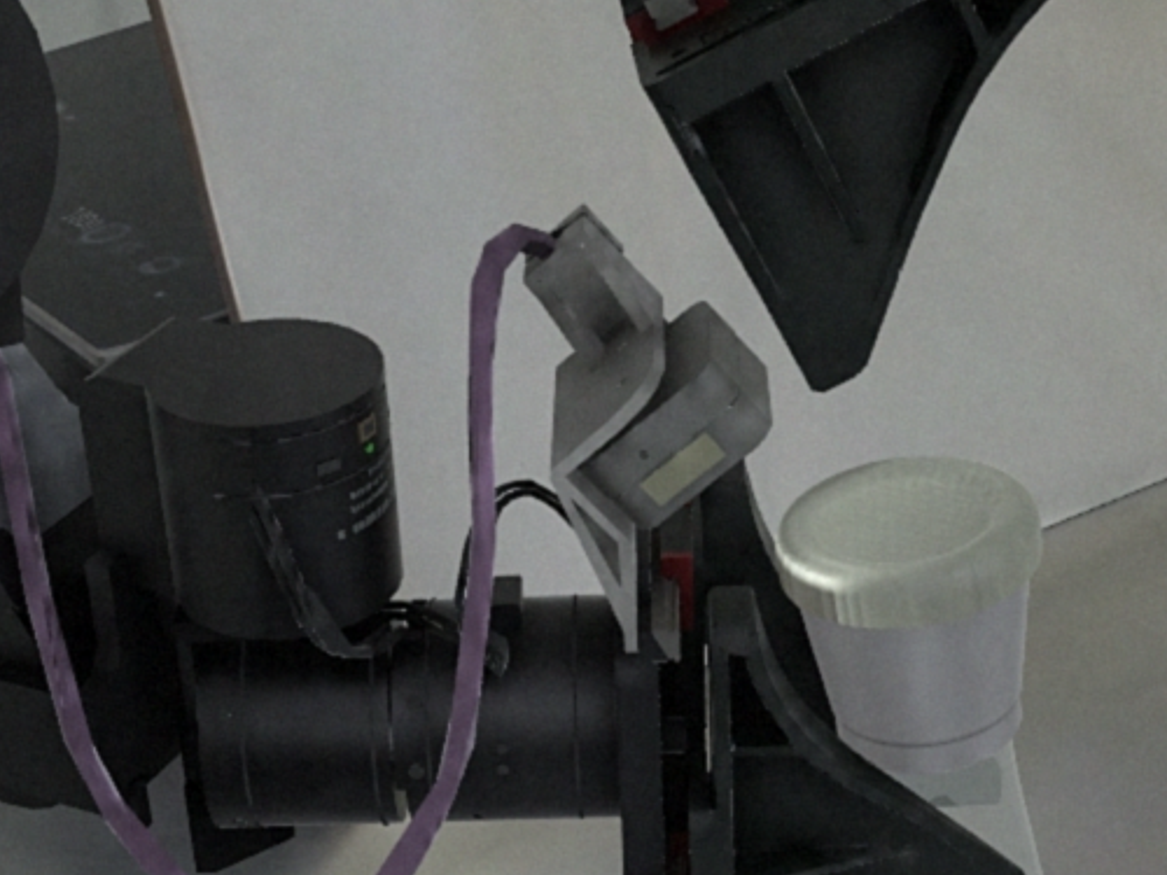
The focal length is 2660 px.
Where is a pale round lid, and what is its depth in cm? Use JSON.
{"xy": [857, 544], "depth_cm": 64.2}
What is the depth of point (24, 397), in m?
0.681
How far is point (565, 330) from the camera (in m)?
0.630
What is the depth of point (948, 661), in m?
0.638
